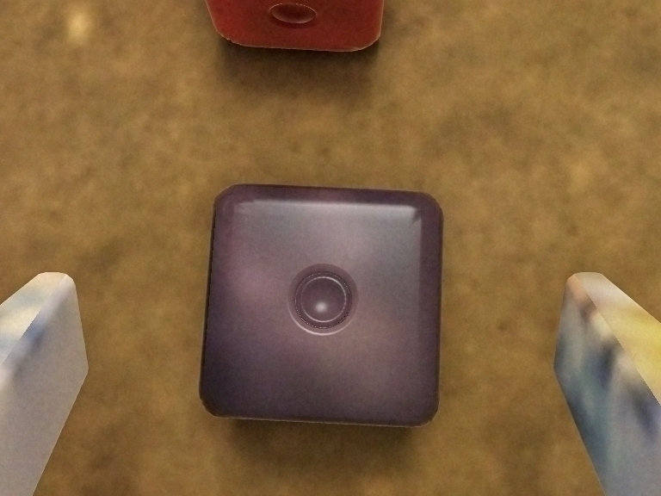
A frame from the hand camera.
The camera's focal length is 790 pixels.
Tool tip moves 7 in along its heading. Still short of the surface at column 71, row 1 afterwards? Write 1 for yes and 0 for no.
0
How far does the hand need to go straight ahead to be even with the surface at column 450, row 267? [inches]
Roughly 1.6 in ahead of the tips.
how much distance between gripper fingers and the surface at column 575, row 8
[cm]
Around 9.3 cm, I'd say.
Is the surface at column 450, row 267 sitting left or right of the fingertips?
My answer: right.
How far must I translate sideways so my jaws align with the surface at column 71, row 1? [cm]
About 5.3 cm left.
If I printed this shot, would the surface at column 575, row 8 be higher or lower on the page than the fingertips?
In the shot, the surface at column 575, row 8 appears higher than the fingertips.
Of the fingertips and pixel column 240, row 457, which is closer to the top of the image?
The fingertips are closer to the top edge than pixel column 240, row 457.
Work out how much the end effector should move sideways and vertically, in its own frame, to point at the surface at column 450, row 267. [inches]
Move 1.0 in right and 0.4 in down.
